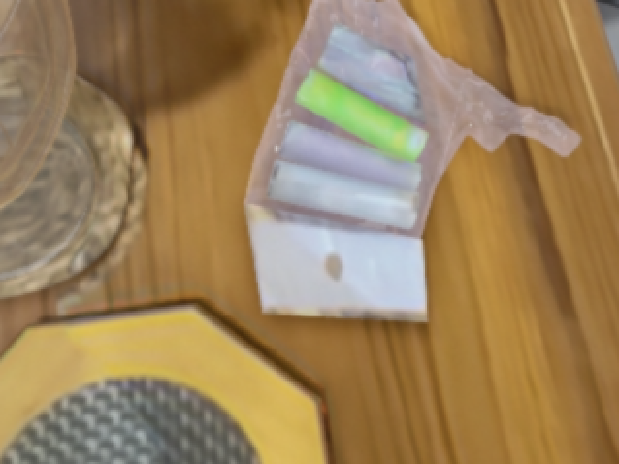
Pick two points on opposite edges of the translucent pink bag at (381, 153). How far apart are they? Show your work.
True size ≈ 13.2 cm
Opposite edges: (265, 312), (451, 60)
Size in pixels = sqrt((451 - 265)^2 + (312 - 60)^2) = 313 px
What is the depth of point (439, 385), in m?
0.278
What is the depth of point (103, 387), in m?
0.249
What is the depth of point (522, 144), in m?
0.318
